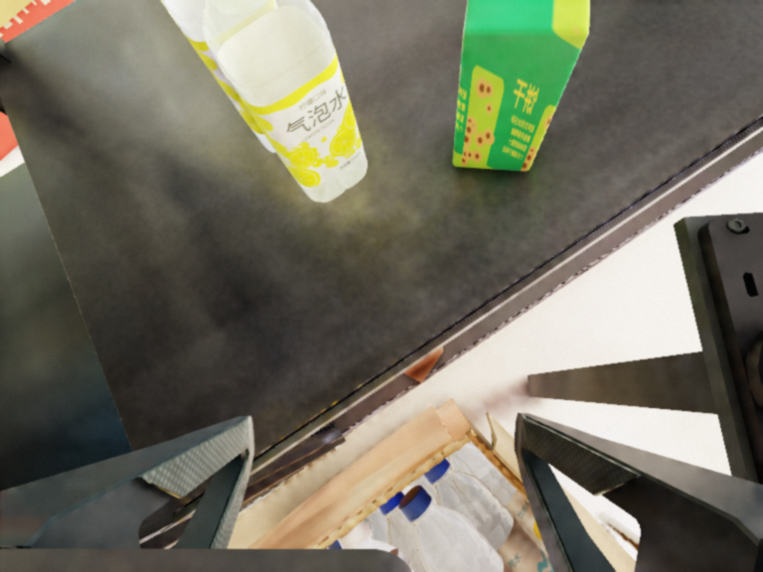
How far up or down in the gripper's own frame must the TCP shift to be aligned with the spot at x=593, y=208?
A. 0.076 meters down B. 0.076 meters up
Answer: B
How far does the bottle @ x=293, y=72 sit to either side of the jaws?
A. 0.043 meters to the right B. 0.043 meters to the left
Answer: B
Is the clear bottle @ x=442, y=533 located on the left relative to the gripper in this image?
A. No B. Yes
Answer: A
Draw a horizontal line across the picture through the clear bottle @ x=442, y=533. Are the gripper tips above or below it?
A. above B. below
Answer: A
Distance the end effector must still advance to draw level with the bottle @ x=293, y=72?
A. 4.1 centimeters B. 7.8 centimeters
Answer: B
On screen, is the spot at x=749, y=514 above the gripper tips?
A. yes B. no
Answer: B
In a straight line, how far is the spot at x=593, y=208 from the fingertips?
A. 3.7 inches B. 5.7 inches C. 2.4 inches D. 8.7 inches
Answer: D
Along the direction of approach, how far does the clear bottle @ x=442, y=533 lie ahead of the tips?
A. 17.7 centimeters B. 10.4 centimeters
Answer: A
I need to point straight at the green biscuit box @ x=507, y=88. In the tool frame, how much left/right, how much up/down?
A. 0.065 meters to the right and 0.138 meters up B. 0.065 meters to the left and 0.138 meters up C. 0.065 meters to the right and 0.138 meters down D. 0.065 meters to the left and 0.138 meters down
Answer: A
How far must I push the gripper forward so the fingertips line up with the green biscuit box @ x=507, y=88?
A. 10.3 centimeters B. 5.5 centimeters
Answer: A
